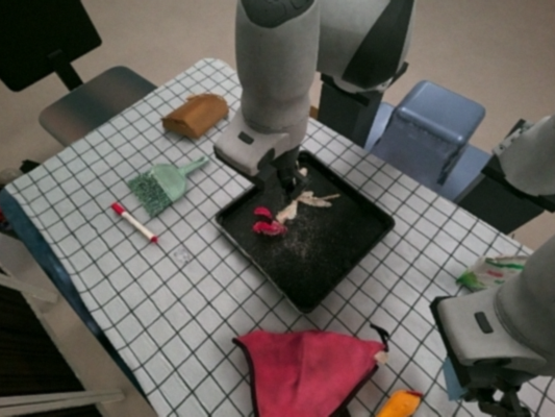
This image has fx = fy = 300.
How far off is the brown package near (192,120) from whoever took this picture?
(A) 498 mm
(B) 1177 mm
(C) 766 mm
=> C
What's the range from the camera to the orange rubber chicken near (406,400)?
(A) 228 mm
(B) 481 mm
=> B
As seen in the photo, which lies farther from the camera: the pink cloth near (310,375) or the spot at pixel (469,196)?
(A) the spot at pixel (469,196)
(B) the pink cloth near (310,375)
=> A
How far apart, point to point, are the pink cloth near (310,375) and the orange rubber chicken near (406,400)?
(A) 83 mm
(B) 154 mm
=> B
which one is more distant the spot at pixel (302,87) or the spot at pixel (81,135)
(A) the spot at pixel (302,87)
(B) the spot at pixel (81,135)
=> B
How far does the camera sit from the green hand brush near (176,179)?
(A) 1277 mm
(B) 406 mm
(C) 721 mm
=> C
